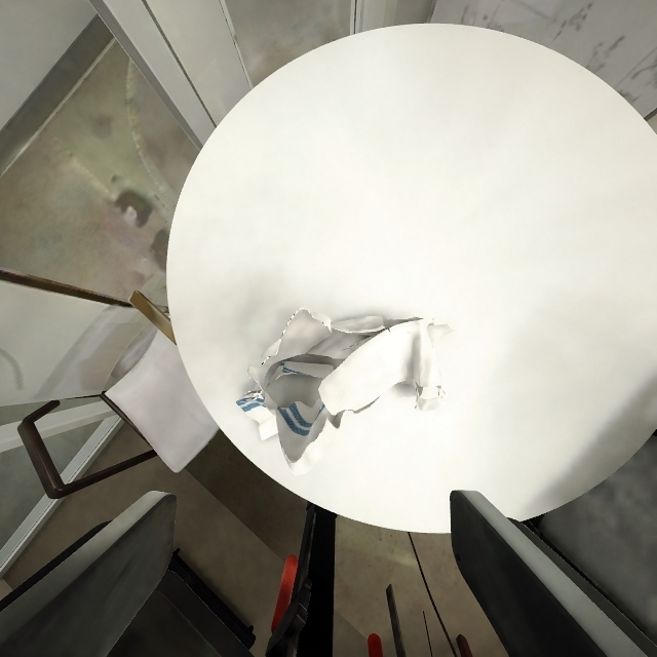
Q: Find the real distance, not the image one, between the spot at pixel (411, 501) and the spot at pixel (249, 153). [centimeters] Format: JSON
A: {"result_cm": 66.7}
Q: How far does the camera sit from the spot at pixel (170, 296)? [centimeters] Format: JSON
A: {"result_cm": 34.7}
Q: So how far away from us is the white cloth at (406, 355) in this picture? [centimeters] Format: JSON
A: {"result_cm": 24.1}
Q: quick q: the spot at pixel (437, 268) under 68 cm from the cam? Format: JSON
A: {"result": true}
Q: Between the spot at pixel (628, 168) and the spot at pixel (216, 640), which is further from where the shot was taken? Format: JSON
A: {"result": "spot at pixel (628, 168)"}
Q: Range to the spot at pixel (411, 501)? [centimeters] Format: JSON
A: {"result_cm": 30.2}
